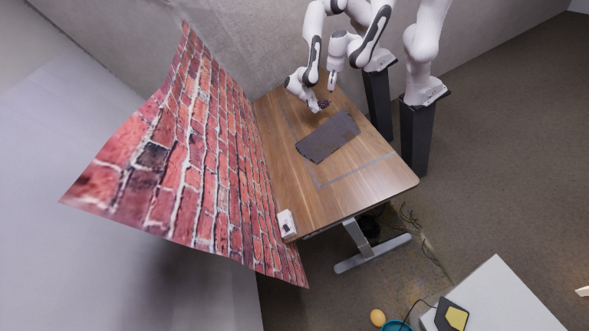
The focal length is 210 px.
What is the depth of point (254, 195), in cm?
104.2
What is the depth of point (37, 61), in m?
1.170
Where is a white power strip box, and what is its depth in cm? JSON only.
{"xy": [284, 221], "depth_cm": 110.4}
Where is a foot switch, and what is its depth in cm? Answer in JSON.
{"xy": [453, 319], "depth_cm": 106.1}
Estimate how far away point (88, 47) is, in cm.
148.9
